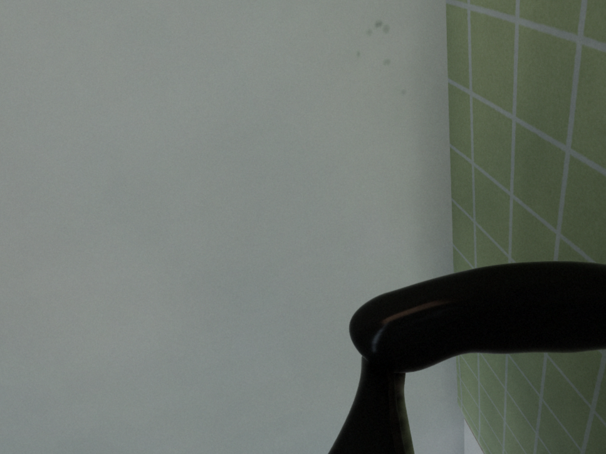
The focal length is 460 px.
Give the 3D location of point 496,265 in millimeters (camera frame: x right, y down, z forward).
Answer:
(42, 8, 98)

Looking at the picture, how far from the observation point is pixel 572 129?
18.8cm

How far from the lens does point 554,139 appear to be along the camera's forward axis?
0.202 m

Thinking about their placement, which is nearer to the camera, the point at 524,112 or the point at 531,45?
the point at 531,45

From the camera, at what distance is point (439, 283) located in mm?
98

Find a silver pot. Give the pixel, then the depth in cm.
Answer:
(564, 295), 9.2 cm

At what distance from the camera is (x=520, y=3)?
0.636 ft

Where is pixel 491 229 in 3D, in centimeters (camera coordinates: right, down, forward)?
(12.4, 0.2, 29.4)

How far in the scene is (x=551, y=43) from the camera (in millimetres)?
184

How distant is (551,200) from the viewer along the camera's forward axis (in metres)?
0.220

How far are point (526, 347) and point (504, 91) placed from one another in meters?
0.170

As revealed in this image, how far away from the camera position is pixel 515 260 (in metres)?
0.277

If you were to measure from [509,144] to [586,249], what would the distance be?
0.067 metres

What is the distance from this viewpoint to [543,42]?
18.8cm

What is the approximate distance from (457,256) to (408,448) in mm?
289

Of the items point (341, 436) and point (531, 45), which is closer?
point (341, 436)

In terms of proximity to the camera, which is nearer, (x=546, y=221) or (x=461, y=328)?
(x=461, y=328)

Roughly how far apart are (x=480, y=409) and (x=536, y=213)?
0.945 ft
